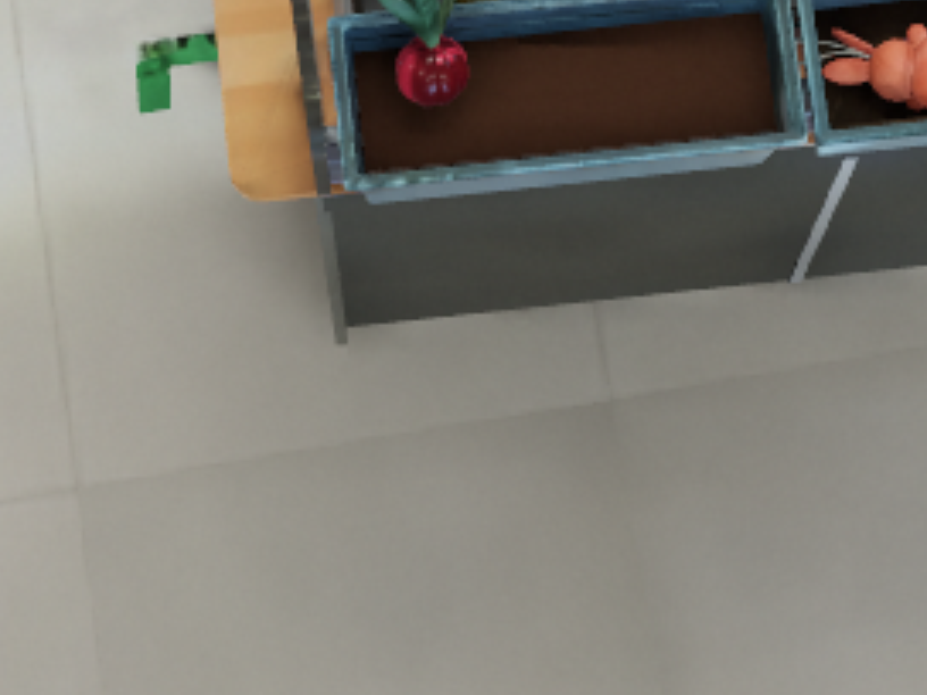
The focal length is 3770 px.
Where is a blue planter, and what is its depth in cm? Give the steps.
Location: (673, 100)
Opposite edges: (337, 111), (796, 65)
Span in the image = √((796 - 337)² + (111 - 65)²) = 461 px
Actual span ≈ 26.1 cm
Distance = focal length × actual span / span in the image = 3770 × 26.1 / 461 = 213.4 cm
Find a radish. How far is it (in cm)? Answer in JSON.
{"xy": [431, 76], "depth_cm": 211.3}
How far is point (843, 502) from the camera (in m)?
2.801
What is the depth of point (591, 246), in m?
2.593
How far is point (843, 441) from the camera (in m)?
2.815
